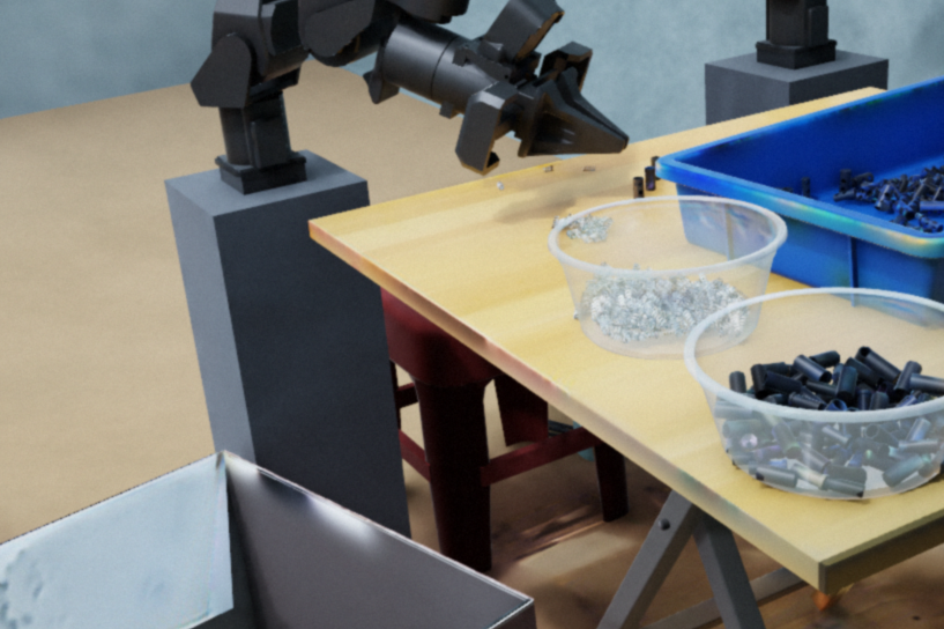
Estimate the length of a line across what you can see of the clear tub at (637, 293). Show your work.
Physical size: about 11.4 cm
Opposite edges: (566, 277), (768, 277)
Apparent size = 768 - 566 = 202 px
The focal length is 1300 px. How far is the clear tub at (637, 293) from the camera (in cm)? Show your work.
Depth = focal length * physical size / apparent size = 1300 * 11.4 / 202 = 73.4 cm
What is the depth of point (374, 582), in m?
1.050
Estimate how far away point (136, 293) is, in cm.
233.7
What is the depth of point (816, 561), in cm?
54.9
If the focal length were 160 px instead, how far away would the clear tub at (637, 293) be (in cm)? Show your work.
Depth = focal length * physical size / apparent size = 160 * 11.4 / 202 = 9.0 cm
